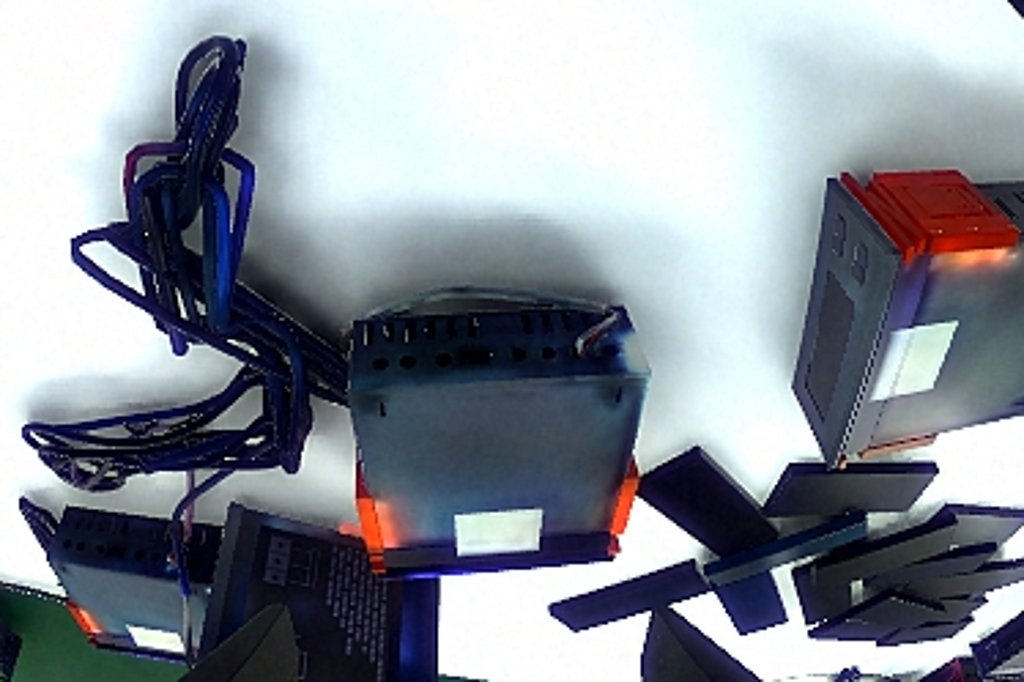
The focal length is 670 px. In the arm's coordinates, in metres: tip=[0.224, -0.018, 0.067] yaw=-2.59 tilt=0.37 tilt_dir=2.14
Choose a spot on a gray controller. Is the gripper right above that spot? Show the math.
Gray controller: pixel (433, 461)
Where the gripper would land: (467, 287)
Error right in the image ≈ -0.009 m
Error up in the image ≈ -0.033 m
Image right, in the arm's axes = (cos(yaw), sin(yaw)) = (cos(-2.59), sin(-2.59)) = (-0.852, -0.524)
Image up, in the arm's axes = (-sin(yaw), cos(yaw)) = (0.524, -0.852)
Move = error right × image right + error up × image up = -0.009 × (-0.852, -0.524) + (-0.033) × (0.524, -0.852) = (-0.010, 0.033) m
Goal = tip + move = (0.224, -0.018) + (-0.010, 0.033) = (0.214, 0.015) m
Length of the move = √((-0.010)² + 0.033²) = 0.034 m
Lined up (within 0.02 m)? 0.034 ≥ 0.02, so no
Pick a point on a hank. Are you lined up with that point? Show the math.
Hank: pixel (223, 89)
Where the gripper would land: (467, 287)
Error right in the image ≈ -0.044 m
Error up in the image ≈ 0.064 m
Image right, in the arm's axes = (cos(yaw), sin(yaw)) = (cos(-2.59), sin(-2.59)) = (-0.852, -0.524)
Image up, in the arm's axes = (-sin(yaw), cos(yaw)) = (0.524, -0.852)
Move = error right × image right + error up × image up = -0.044 × (-0.852, -0.524) + 0.064 × (0.524, -0.852) = (0.071, -0.031) m
Goal = tip + move = (0.224, -0.018) + (0.071, -0.031) = (0.295, -0.049) m
Length of the move = √(0.071² + (-0.031)²) = 0.077 m
Lined up (within 0.02 m)? 0.077 ≥ 0.02, so no
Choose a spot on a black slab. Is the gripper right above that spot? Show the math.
Black slab: pixel (674, 494)
Where the gripper would land: (467, 287)
Error right in the image ≈ 0.074 m
Error up in the image ≈ -0.087 m
Image right, in the arm's axes = (cos(yaw), sin(yaw)) = (cos(-2.59), sin(-2.59)) = (-0.852, -0.524)
Image up, in the arm's axes = (-sin(yaw), cos(yaw)) = (0.524, -0.852)
Move = error right × image right + error up × image up = 0.074 × (-0.852, -0.524) + (-0.087) × (0.524, -0.852) = (-0.109, 0.035) m
Goal = tip + move = (0.224, -0.018) + (-0.109, 0.035) = (0.115, 0.017) m
Length of the move = √((-0.109)² + 0.035²) = 0.114 m
Lined up (within 0.02 m)? 0.114 ≥ 0.02, so no
